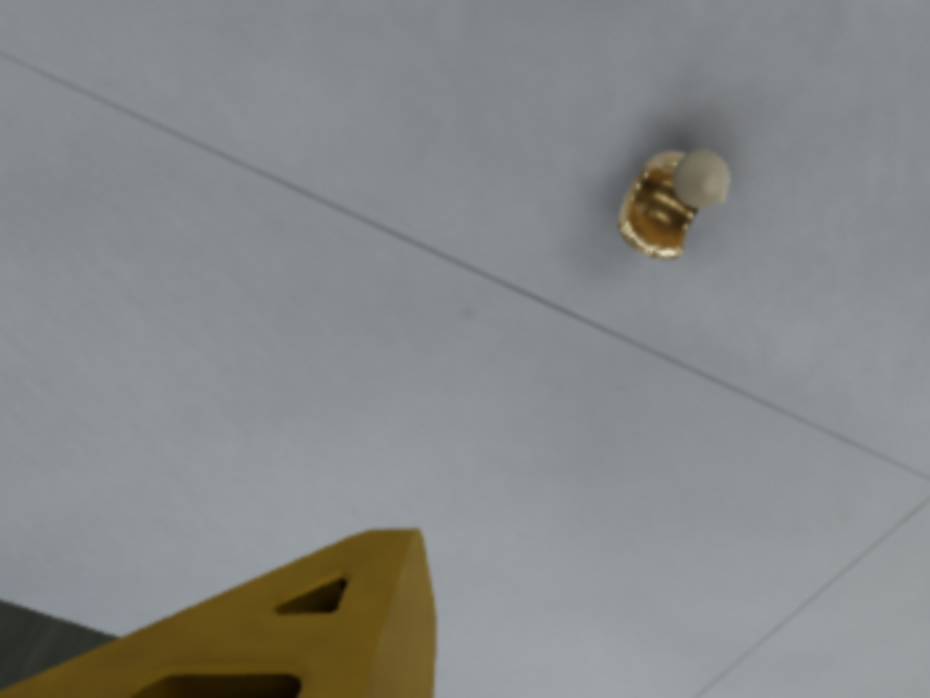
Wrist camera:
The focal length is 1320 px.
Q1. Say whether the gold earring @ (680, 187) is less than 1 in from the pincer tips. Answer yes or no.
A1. no

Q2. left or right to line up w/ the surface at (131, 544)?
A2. left

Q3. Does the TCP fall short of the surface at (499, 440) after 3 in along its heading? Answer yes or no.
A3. no

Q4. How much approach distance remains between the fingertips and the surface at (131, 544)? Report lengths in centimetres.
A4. approx. 6.6 cm

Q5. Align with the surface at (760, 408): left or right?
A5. right

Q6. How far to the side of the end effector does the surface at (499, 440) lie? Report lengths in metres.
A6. 0.026 m to the left

